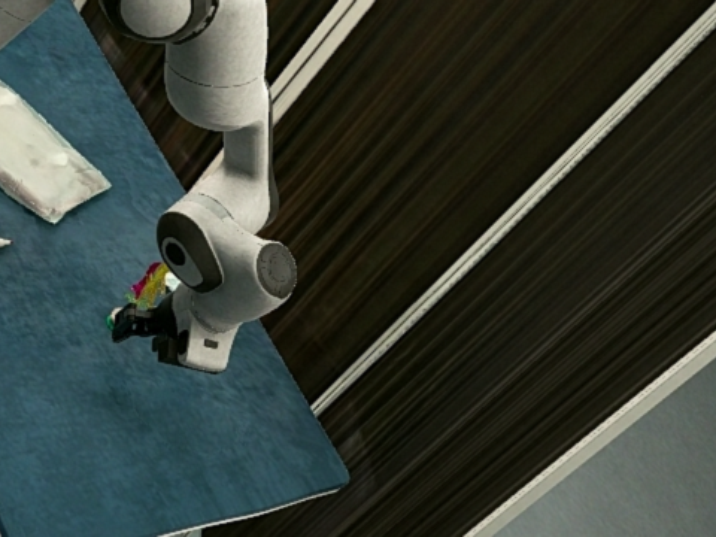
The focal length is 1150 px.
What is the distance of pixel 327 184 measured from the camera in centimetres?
213.8

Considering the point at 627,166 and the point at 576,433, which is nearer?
the point at 576,433

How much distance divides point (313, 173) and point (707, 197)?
2.715ft

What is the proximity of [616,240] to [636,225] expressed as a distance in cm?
3.9

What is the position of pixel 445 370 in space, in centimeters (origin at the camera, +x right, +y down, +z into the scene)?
(14.6, 17.1, 191.6)

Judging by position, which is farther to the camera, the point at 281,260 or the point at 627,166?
the point at 627,166

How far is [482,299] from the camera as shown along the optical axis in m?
1.931

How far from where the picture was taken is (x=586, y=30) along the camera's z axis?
1846 millimetres

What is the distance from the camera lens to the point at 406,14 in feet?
6.494

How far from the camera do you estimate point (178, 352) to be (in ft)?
4.896

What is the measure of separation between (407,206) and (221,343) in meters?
0.666

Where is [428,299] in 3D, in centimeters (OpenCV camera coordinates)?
(12.9, 5.6, 208.3)

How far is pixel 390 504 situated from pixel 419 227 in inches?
20.16

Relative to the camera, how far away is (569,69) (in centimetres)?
187.6

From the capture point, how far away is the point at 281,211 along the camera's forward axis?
2.199 m

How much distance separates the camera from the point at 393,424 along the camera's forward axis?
1.980m

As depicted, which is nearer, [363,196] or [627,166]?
[627,166]
